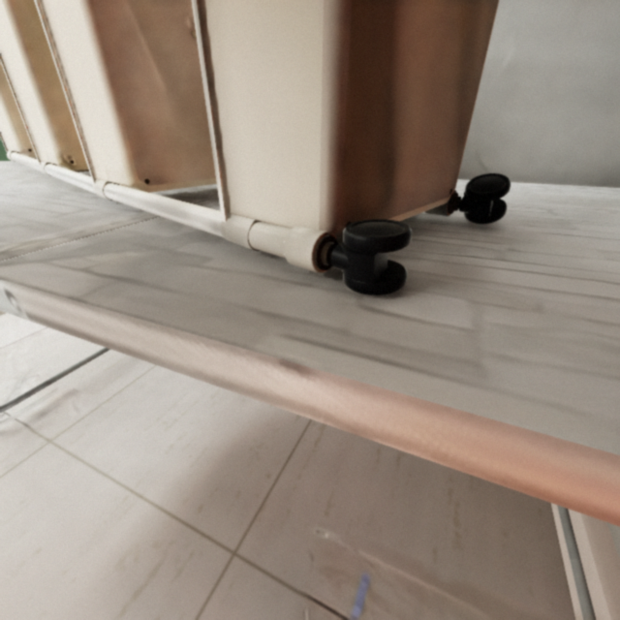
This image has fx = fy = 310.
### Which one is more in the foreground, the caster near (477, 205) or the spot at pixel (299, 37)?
Looks like the spot at pixel (299, 37).

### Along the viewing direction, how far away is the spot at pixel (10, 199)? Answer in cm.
Roughly 31.3 centimeters.

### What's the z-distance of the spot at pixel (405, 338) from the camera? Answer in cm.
That's 10.9 centimeters.

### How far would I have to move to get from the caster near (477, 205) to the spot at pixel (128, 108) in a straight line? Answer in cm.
Close to 28.3 centimeters.

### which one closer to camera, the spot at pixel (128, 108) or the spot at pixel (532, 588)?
Looks like the spot at pixel (128, 108).

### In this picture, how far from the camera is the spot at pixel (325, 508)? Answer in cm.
That's 51.1 centimeters.

